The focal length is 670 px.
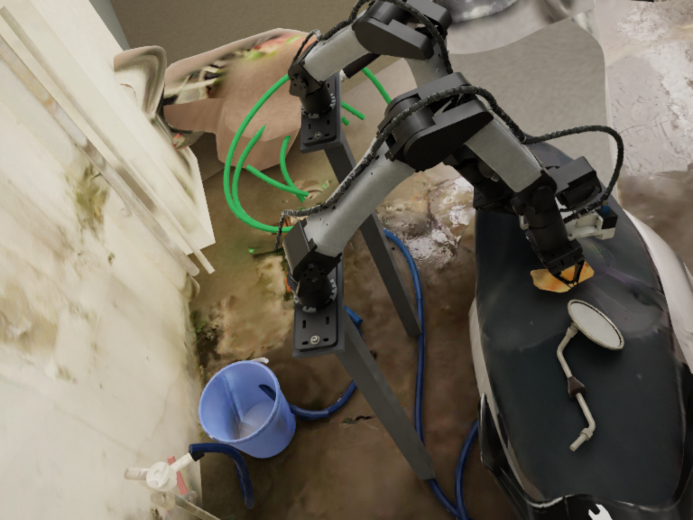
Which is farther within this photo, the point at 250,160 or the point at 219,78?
the point at 250,160

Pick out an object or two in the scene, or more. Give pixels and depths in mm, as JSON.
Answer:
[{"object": "green hose", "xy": [233, 208], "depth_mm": 2493}, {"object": "blue bucket", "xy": [241, 401], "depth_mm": 2167}, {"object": "blue water hose", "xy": [212, 446], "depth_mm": 1596}, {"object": "orange sponge", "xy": [543, 277], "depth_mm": 1225}, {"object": "round side mirror", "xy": [578, 315], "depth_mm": 1125}]

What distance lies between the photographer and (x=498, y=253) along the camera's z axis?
139.2 cm

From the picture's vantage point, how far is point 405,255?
7.738 feet

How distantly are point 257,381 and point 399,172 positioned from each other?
1.341 metres

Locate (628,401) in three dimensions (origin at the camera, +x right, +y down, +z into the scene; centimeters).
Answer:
(44.8, 22.4, 107.1)

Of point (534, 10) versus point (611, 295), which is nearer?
point (611, 295)

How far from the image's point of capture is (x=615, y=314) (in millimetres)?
1171

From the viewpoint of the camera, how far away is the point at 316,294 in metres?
1.082

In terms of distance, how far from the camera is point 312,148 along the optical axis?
1350mm

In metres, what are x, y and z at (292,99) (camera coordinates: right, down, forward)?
(-0.209, -0.622, 2.618)

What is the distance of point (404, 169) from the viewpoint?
36.45 inches

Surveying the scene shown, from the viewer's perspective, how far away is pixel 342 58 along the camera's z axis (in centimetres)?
118.3

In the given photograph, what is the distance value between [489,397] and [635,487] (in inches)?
13.71

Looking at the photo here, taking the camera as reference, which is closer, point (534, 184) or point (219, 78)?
point (534, 184)

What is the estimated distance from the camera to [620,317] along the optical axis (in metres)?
1.165

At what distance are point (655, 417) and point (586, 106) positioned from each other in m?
0.920

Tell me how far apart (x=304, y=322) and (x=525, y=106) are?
3.091 ft
